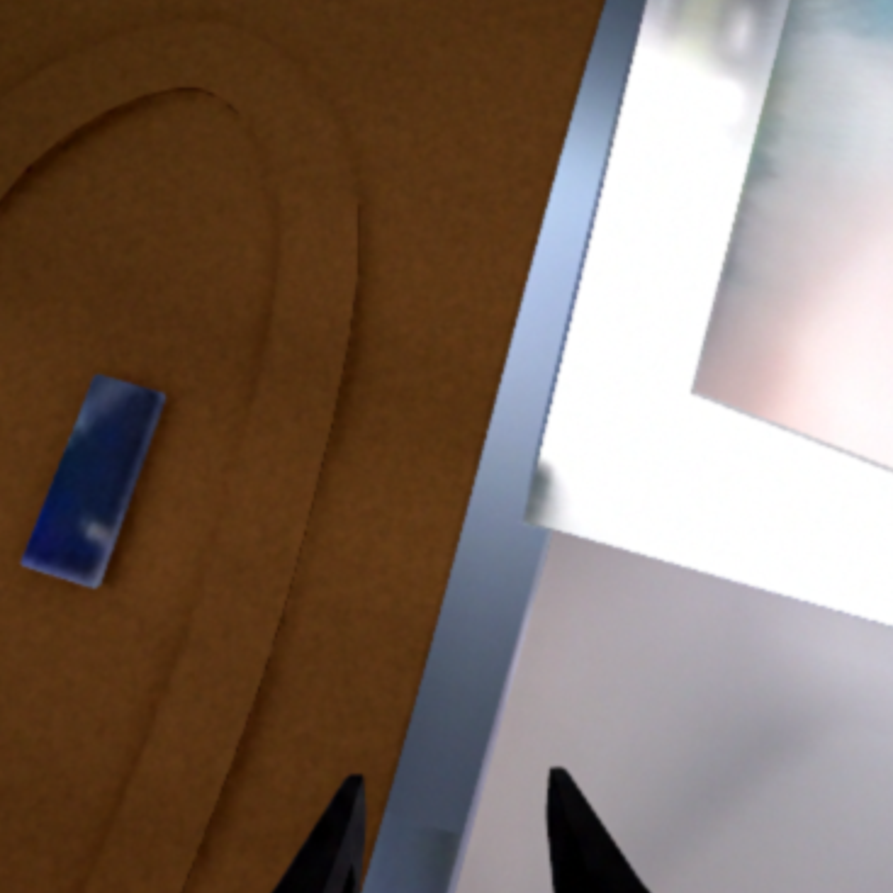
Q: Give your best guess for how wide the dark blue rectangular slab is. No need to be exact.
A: 2 cm
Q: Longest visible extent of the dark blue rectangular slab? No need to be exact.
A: 6 cm
